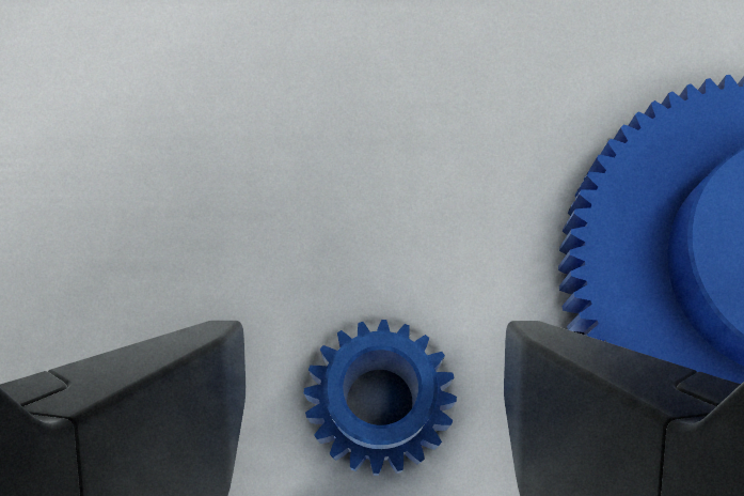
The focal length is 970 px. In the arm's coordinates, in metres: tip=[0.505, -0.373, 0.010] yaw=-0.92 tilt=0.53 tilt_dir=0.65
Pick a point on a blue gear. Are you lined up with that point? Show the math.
Blue gear: at (408, 356)
Going straight down, the gripper lands at: (375, 394)
Gap right in the picture ~ 0.004 m
Gap up in the picture ~ 0.002 m
Picture right, in the arm's axes = (cos(yaw), sin(yaw)) = (cos(-0.92), sin(-0.92)) = (0.606, -0.796)
Picture up, in the arm's axes = (-sin(yaw), cos(yaw)) = (0.796, 0.606)
Move = gap right * picture right + gap up * picture up = 0.004 * (0.606, -0.796) + 0.002 * (0.796, 0.606) = (0.004, -0.002) m
Goal = tip + move = (0.505, -0.373) + (0.004, -0.002) = (0.509, -0.375) m
Length of the move = sqrt(0.004**2 + (-0.002)**2) = 0.004 m
Lined up (within 0.02 m)? 0.004 < 0.02, so yes
